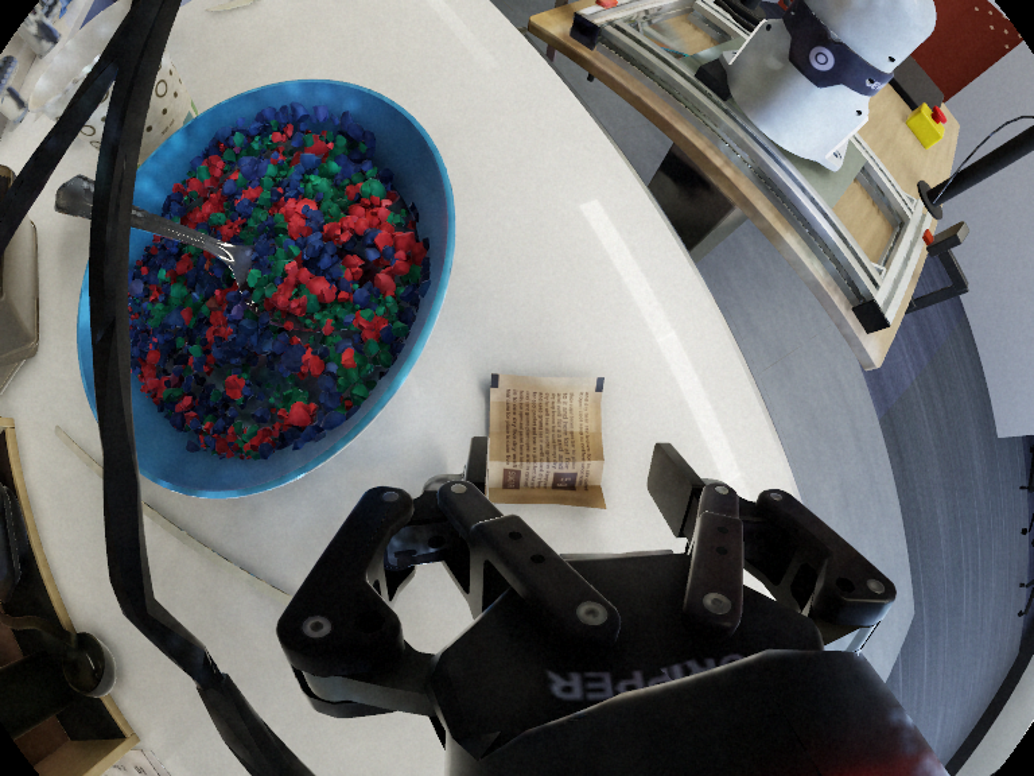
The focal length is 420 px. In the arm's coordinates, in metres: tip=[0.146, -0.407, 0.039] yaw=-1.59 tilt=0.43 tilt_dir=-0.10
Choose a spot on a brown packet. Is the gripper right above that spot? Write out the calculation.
Brown packet: at (531, 433)
Spot straight below the gripper: (563, 454)
Offset right in the picture ≈ -0.014 m
Offset up in the picture ≈ 0.009 m
Picture right, in the arm's axes = (cos(yaw), sin(yaw)) = (cos(-1.59), sin(-1.59)) = (-0.019, -1.000)
Picture up, in the arm's axes = (-sin(yaw), cos(yaw)) = (1.000, -0.019)
Move = offset right × picture right + offset up × picture up = -0.014 × (-0.019, -1.000) + 0.009 × (1.000, -0.019) = (0.009, 0.014) m
Target = tip + move = (0.146, -0.407) + (0.009, 0.014) = (0.155, -0.393) m
Length of the move = √(0.009² + 0.014²) = 0.017 m
Lined up (within 0.02 m)? 0.017 < 0.02, so yes
